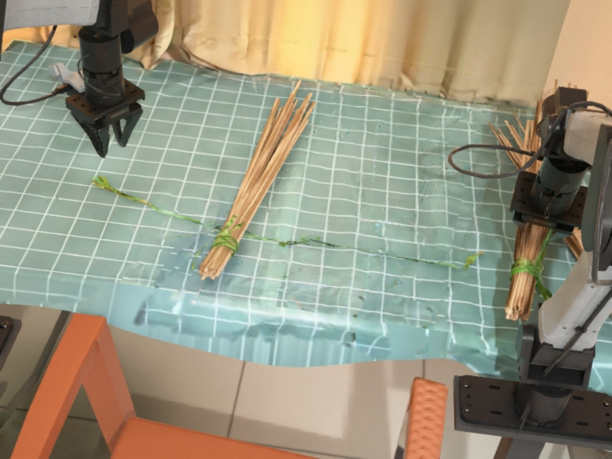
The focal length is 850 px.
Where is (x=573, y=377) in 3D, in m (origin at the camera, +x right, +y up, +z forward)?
(0.329, -0.182, 1.050)

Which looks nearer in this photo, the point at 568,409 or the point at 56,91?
the point at 568,409

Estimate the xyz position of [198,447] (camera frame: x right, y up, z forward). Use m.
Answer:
(-0.158, -0.319, 1.249)

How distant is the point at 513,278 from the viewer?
118.0 centimetres

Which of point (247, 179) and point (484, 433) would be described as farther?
point (247, 179)

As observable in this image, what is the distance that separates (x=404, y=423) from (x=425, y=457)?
10.9cm

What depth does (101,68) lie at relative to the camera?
120.5cm

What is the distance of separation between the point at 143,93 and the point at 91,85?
10.2 centimetres

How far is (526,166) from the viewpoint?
3.466ft

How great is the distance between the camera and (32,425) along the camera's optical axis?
1060 millimetres

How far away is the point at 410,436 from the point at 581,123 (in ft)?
1.418

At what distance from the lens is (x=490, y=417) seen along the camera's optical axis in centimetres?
108.4

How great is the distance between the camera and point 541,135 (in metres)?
1.067

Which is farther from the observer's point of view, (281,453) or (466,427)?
(281,453)

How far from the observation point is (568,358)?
3.337ft

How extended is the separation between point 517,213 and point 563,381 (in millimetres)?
262

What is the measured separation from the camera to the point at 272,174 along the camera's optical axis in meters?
1.394
